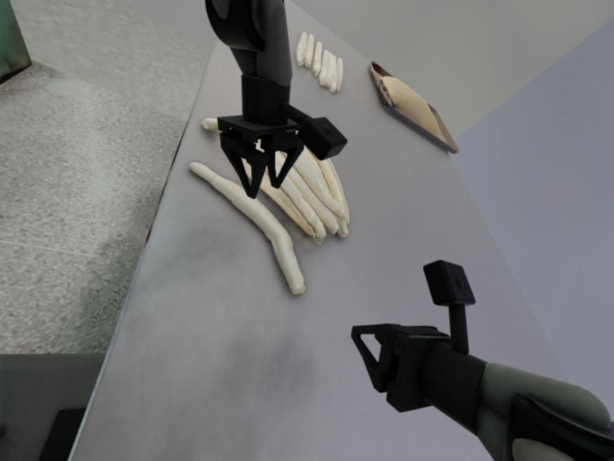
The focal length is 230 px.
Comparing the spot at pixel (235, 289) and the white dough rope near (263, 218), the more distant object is the white dough rope near (263, 218).
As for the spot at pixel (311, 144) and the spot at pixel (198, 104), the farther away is the spot at pixel (198, 104).
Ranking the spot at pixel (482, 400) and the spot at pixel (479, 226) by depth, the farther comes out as the spot at pixel (479, 226).
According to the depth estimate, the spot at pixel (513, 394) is 156 mm from the camera.
